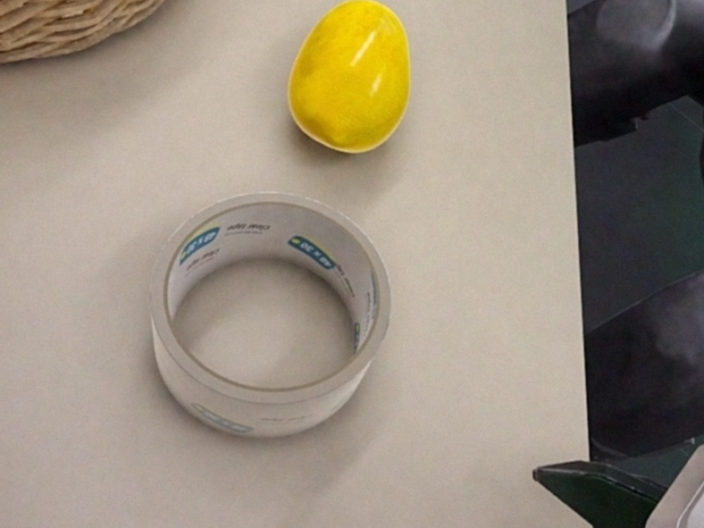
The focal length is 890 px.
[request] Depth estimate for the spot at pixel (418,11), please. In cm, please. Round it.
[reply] roughly 46 cm
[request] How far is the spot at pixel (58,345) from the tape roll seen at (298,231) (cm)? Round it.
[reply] roughly 10 cm
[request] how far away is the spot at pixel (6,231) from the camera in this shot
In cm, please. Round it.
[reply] roughly 38 cm
